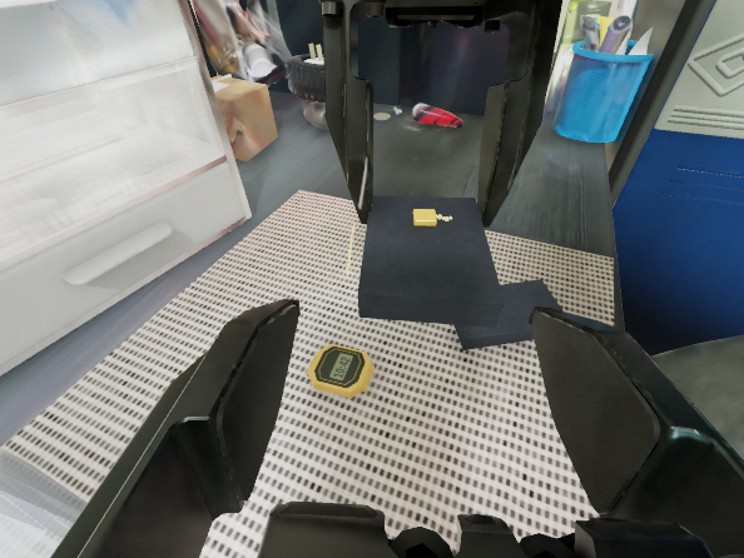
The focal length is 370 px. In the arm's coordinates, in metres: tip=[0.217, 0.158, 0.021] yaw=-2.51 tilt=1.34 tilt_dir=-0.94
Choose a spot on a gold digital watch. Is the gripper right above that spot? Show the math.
Gold digital watch: pixel (357, 369)
Where the gripper would land: (404, 464)
Offset right in the picture ≈ -0.029 m
Offset up in the picture ≈ 0.053 m
Picture right, in the arm's axes = (cos(yaw), sin(yaw)) = (cos(-2.51), sin(-2.51)) = (-0.807, -0.590)
Picture up, in the arm's axes = (-sin(yaw), cos(yaw)) = (0.590, -0.807)
Move = offset right × picture right + offset up × picture up = -0.029 × (-0.807, -0.590) + 0.053 × (0.590, -0.807) = (0.055, -0.026) m
Target = tip + move = (0.217, 0.158) + (0.055, -0.026) = (0.272, 0.132) m
Distance to move = √(0.055² + (-0.026)²) = 0.061 m
Lined up (within 0.02 m)? 0.061 ≥ 0.02, so no
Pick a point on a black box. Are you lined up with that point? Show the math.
Black box: pixel (454, 272)
Where the gripper would land: (404, 464)
Offset right in the picture ≈ 0.013 m
Offset up in the picture ≈ 0.021 m
Picture right, in the arm's axes = (cos(yaw), sin(yaw)) = (cos(-2.51), sin(-2.51)) = (-0.807, -0.590)
Picture up, in the arm's axes = (-sin(yaw), cos(yaw)) = (0.590, -0.807)
Move = offset right × picture right + offset up × picture up = 0.013 × (-0.807, -0.590) + 0.021 × (0.590, -0.807) = (0.002, -0.025) m
Target = tip + move = (0.217, 0.158) + (0.002, -0.025) = (0.219, 0.133) m
Distance to move = √(0.002² + (-0.025)²) = 0.025 m
Lined up (within 0.02 m)? 0.025 ≥ 0.02, so no
